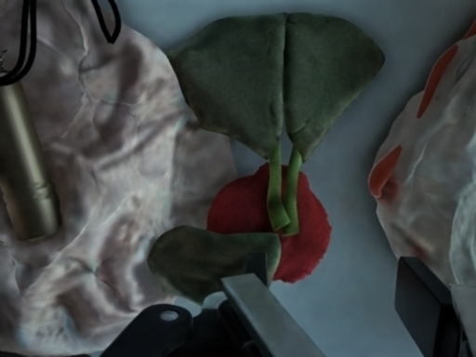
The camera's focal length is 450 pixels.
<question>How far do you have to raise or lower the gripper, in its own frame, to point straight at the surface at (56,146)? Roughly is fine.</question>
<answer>Up by 3 centimeters</answer>
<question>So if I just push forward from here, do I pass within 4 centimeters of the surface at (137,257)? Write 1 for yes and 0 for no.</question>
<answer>0</answer>
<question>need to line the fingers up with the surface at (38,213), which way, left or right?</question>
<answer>Left</answer>
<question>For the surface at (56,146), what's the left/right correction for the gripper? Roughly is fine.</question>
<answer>Left by 14 centimeters</answer>
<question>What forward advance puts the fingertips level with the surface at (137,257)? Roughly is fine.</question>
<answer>9 centimeters</answer>
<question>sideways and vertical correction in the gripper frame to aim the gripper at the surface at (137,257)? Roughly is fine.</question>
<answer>Left by 10 centimeters, down by 3 centimeters</answer>
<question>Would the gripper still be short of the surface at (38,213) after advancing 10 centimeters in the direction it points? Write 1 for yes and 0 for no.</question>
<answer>0</answer>
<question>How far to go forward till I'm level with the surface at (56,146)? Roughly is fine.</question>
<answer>9 centimeters</answer>
